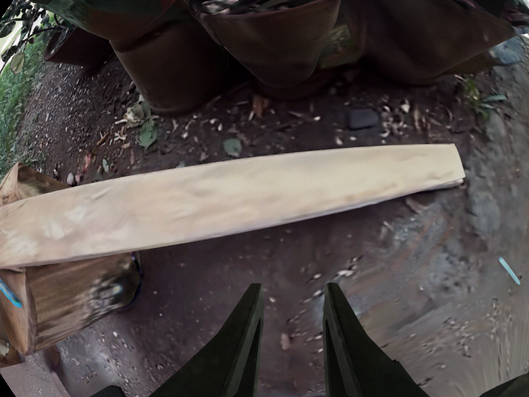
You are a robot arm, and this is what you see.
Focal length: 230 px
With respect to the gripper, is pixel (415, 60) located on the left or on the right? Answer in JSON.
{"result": "right"}
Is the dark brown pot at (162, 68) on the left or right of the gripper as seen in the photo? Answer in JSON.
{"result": "left"}
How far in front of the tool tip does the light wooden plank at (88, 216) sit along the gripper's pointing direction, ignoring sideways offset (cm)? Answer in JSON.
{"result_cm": 6.2}
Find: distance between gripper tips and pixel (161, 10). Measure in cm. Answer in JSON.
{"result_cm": 36.8}
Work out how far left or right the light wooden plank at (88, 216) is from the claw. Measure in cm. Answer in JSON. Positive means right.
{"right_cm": -19.2}
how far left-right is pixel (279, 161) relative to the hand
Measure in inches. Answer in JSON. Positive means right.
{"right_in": -0.6}
